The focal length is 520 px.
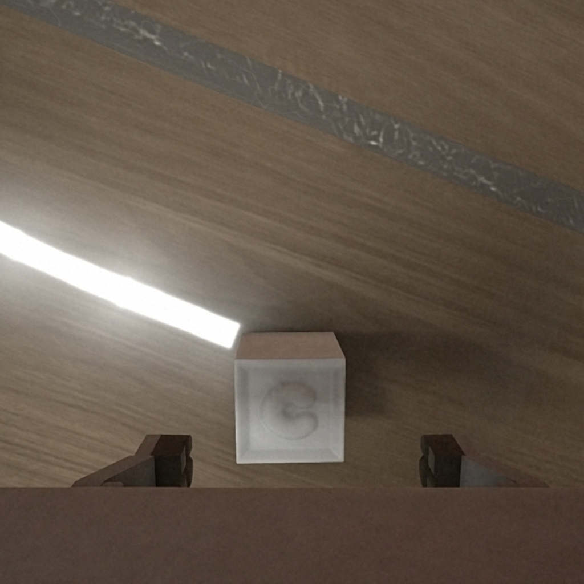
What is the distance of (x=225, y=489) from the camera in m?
0.126

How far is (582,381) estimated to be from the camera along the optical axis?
0.297 meters

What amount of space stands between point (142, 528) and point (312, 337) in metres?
0.171

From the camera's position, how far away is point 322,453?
9.59 inches

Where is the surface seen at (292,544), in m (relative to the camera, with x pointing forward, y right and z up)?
(0.105, 0.000, -0.051)

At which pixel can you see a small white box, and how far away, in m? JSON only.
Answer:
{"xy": [280, 426], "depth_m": 0.240}

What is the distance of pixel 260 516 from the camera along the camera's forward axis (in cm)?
11.3

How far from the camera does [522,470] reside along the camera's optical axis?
305mm

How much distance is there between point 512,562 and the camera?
10.0cm

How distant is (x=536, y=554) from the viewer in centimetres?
10.2

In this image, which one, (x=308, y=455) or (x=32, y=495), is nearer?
(x=32, y=495)

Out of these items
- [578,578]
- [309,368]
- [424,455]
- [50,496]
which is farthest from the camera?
[309,368]

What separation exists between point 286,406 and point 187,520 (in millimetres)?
129

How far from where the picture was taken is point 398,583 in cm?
9.5

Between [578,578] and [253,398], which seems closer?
[578,578]

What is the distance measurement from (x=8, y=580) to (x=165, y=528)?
2.9cm

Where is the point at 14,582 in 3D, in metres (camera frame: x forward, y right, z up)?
(0.095, -0.051, -0.053)
